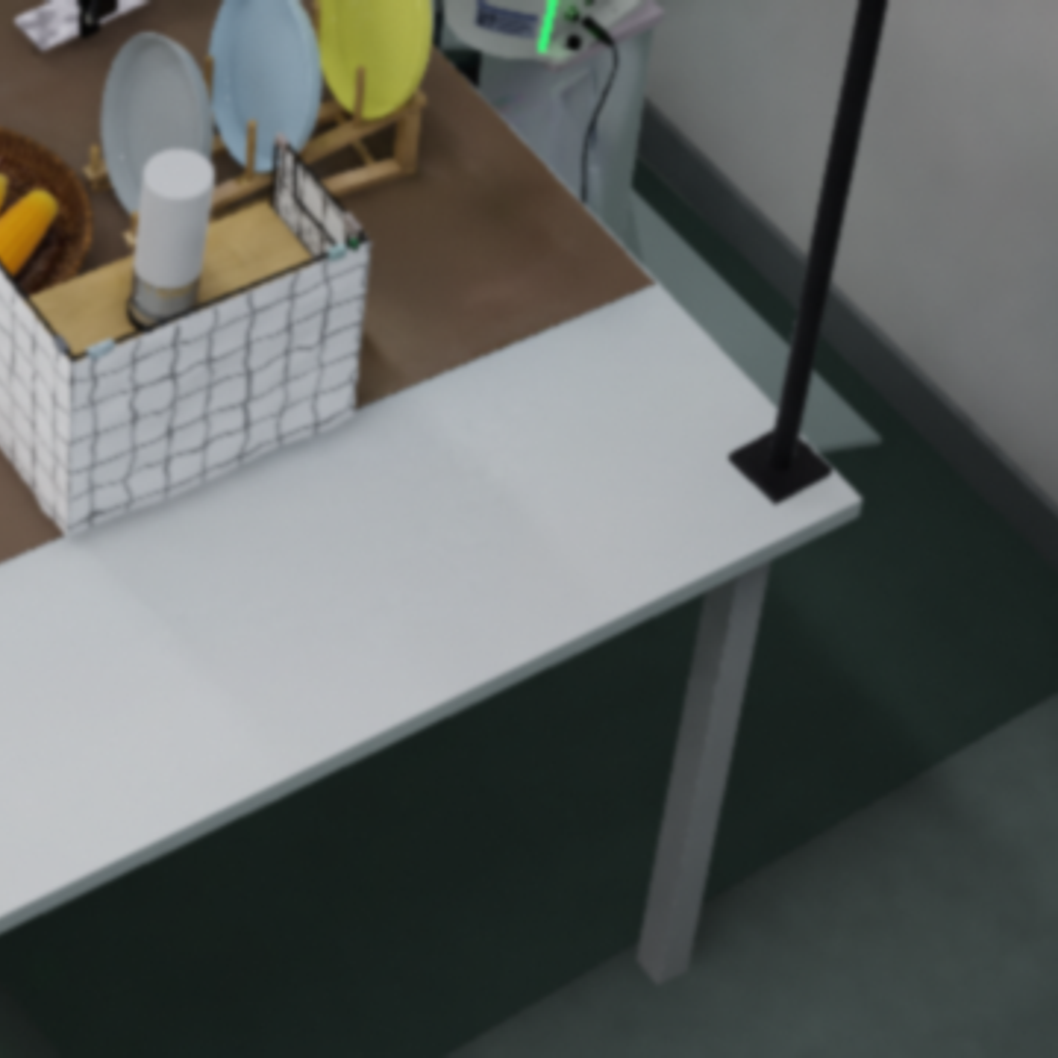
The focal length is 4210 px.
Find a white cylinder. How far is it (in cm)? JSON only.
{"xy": [163, 239], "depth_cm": 370.3}
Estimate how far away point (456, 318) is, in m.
4.035
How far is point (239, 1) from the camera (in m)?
4.087
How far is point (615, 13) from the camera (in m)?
4.476
